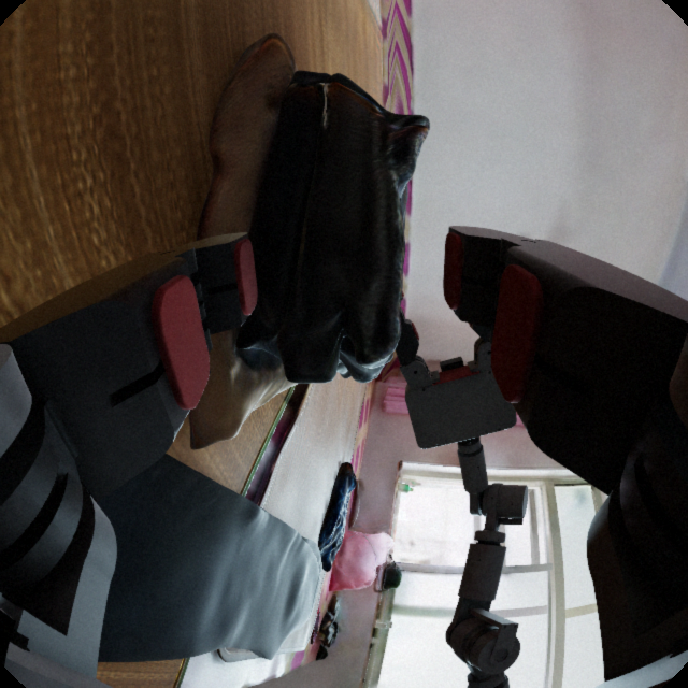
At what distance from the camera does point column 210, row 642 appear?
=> About 7.7in from the camera.
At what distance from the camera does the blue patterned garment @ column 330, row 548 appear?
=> About 32.6in from the camera.
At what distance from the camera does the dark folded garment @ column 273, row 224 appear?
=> About 7.5in from the camera.
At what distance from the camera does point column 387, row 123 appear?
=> About 7.1in from the camera.
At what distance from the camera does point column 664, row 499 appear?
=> About 0.9in from the camera.
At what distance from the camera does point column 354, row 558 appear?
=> About 44.5in from the camera.
